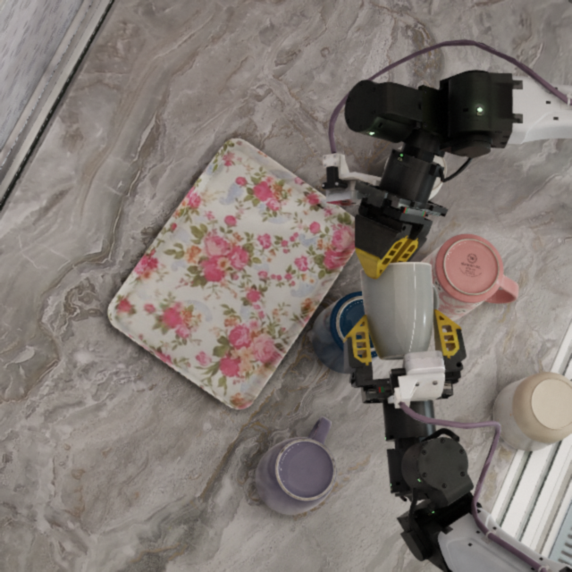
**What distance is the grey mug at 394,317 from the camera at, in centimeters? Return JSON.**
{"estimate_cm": 202}

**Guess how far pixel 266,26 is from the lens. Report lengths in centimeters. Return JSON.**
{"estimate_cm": 234}

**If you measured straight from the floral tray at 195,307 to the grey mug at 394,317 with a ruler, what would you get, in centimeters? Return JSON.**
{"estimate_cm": 31}

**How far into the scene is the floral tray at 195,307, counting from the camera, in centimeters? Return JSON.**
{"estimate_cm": 223}

